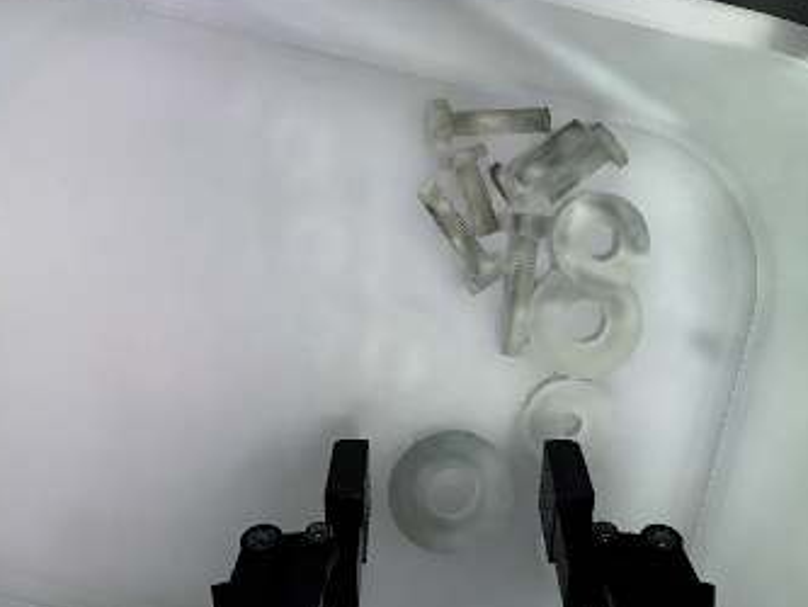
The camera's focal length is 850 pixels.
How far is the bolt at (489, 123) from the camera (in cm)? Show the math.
Real size ≈ 2.6 cm
Edge pixels: (431, 123), (550, 123)
Size in the image = 550 − 431 = 119 px
Distance from the camera = focal length × real size / size in the image = 850 × 2.6 / 119 = 18.6 cm
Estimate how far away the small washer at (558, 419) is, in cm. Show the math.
Real size ≈ 2.1 cm
Edge pixels: (524, 416), (615, 425)
Size in the image = √((615 − 524)² + (425 − 416)²) = 91 px
Distance from the camera = focal length × real size / size in the image = 850 × 2.1 / 91 = 19.6 cm
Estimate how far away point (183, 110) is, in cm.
18.9
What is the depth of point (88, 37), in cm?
18.7
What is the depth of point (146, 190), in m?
0.190
